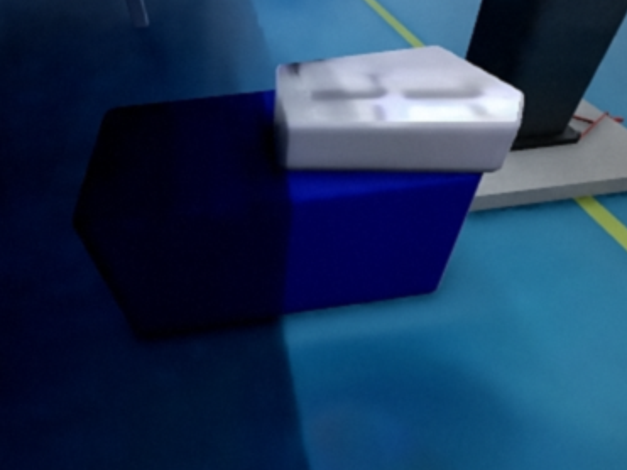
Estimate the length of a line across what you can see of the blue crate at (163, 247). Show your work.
Real size ≈ 42.3 cm
Edge pixels: (72, 227), (479, 181)
Size in pixels = √((479 − 72)² + (227 − 181)²) = 410 px
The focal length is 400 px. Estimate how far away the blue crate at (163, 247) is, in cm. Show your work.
Distance from the camera = focal length × real size ÷ size in pixels = 400 × 42.3 ÷ 410 = 41.3 cm
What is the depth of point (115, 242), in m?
0.415
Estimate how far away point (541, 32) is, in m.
0.591
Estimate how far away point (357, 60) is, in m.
0.494
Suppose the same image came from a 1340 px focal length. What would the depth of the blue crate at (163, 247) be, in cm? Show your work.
Distance from the camera = focal length × real size ÷ size in pixels = 1340 × 42.3 ÷ 410 = 138.2 cm
